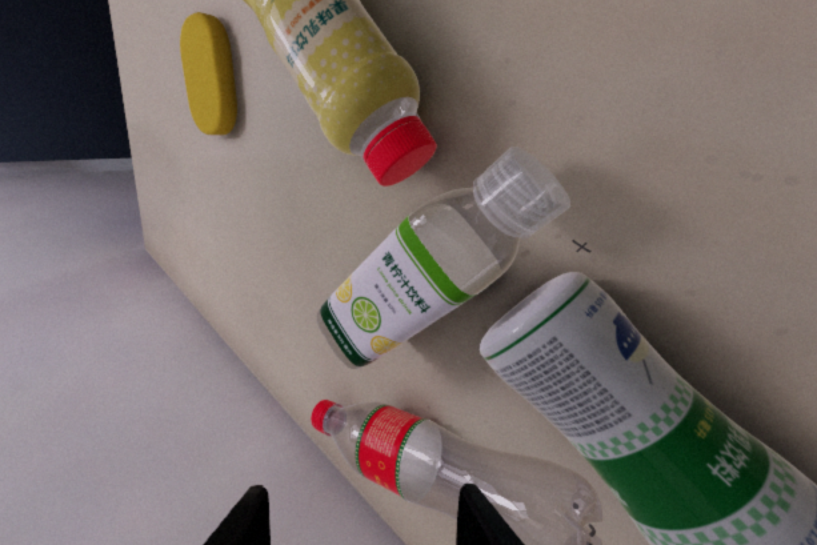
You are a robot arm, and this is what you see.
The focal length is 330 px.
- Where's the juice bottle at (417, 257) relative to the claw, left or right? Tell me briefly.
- Going by the photo, right.
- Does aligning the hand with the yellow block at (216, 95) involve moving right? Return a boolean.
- false
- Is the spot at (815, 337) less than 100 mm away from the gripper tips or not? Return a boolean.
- false
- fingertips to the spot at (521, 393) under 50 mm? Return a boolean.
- false
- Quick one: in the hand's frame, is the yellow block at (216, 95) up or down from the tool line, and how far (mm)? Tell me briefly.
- 211 mm up in the tool frame.
